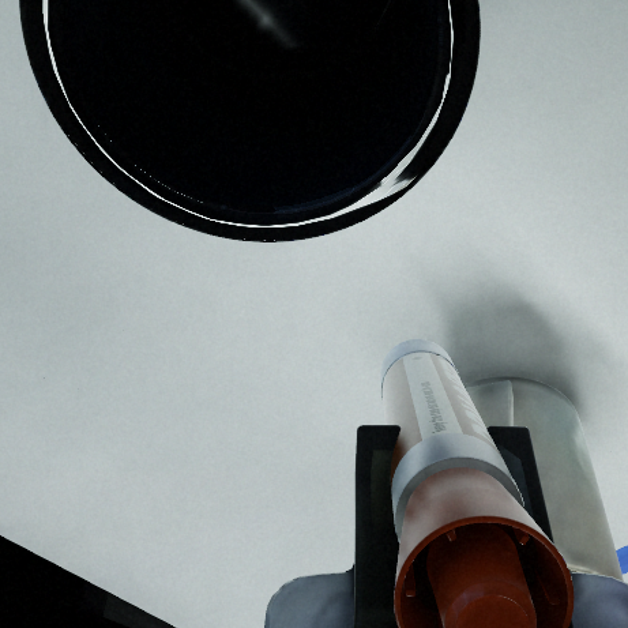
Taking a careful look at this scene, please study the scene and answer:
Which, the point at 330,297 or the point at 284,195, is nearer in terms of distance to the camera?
the point at 284,195

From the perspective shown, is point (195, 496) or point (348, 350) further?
point (195, 496)

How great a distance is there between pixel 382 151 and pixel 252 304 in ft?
0.50

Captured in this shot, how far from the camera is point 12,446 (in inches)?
16.36

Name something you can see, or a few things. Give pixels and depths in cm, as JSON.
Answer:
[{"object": "cylinder", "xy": [412, 373], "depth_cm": 16.1}]

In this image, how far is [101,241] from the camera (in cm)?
33.8

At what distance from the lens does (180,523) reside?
450 millimetres

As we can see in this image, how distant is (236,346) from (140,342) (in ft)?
0.14

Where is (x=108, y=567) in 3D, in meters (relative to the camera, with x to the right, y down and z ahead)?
(-0.118, 0.146, 0.478)

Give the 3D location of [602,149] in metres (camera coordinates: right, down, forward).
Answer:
(0.107, -0.061, 0.303)

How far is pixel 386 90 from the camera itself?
0.777 feet

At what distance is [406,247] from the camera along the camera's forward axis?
0.33 meters

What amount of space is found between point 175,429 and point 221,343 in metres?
0.06

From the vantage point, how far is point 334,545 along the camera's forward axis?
458 mm

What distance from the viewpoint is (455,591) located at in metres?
0.08

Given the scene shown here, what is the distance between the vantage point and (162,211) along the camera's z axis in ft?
0.72

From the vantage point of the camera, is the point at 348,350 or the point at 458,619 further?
the point at 348,350

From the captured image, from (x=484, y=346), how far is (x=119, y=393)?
0.17 meters
